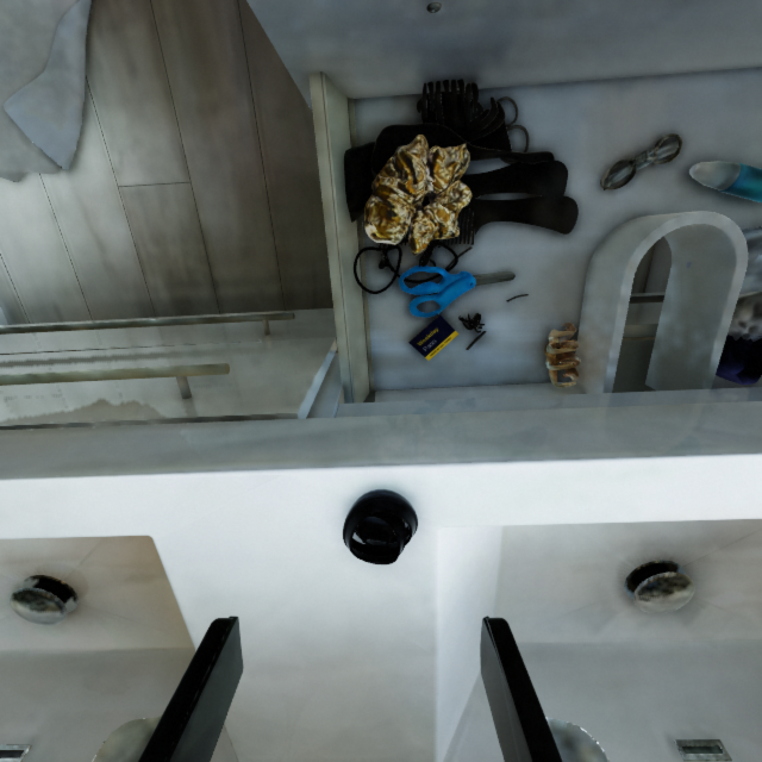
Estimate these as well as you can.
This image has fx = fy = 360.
Query: How far must the fingertips go to be at the spot at pixel (x=487, y=193)? Report lengths in cm.
Result: 40.7 cm.
Query: The spot at pixel (x=616, y=491) is how far from the camera? Report lengths in cm.
Result: Looks like 22.6 cm.
Query: distance left right from fingers to the spot at pixel (x=616, y=491)? Report lengths in cm.
Result: I'd say 15.4 cm right.
Query: Lining up with the spot at pixel (x=618, y=247) — what's the left/right and up/down move for the gripper? Report lengths in cm.
Result: Move the gripper 25.4 cm right and 15.0 cm up.
Query: The spot at pixel (x=618, y=247) — how far ahead of the fingertips along the approach axis? Report lengths in cm.
Result: 29.8 cm.
